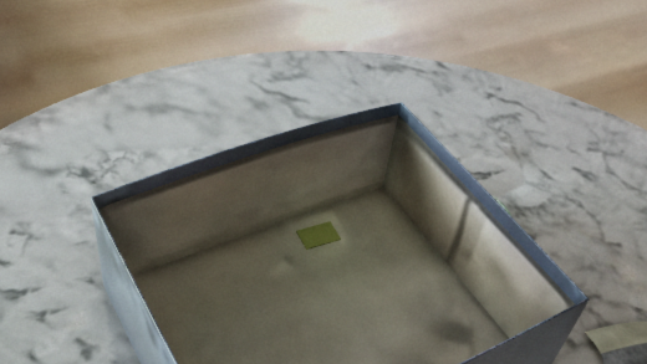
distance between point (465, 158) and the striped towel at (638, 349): 28.6 cm
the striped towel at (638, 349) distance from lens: 73.6 cm
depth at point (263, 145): 73.8 cm
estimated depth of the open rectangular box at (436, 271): 79.1 cm
